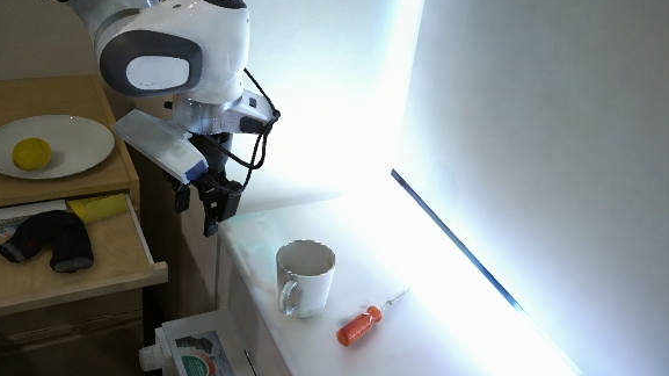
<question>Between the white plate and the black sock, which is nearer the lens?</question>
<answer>the black sock</answer>
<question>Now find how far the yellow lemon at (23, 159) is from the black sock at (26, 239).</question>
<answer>about 0.20 m</answer>
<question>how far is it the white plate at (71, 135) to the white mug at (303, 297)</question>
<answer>about 0.79 m</answer>
